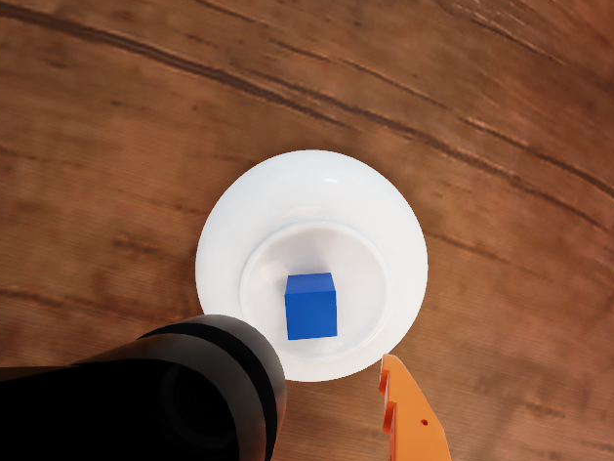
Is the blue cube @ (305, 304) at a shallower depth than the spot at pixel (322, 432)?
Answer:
yes
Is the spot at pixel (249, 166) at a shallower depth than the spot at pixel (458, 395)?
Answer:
yes
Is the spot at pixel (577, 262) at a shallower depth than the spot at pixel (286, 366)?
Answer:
no
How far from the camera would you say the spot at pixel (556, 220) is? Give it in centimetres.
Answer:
16.3
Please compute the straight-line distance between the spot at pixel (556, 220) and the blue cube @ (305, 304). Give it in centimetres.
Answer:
18.9
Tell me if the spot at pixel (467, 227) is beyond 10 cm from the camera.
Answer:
yes
